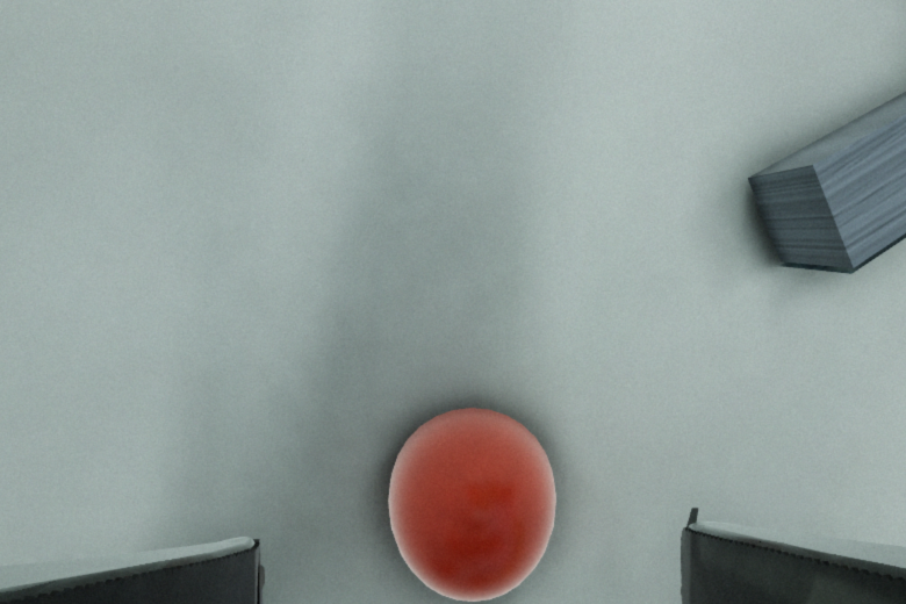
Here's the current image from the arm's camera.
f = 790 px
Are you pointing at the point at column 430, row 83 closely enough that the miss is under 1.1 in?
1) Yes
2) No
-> 2
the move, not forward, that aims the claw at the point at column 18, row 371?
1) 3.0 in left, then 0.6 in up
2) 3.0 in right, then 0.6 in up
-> 1
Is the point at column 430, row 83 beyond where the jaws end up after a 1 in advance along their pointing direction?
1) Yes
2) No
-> 1
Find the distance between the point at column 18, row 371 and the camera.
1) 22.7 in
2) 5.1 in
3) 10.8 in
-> 2
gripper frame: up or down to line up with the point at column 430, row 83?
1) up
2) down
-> 1
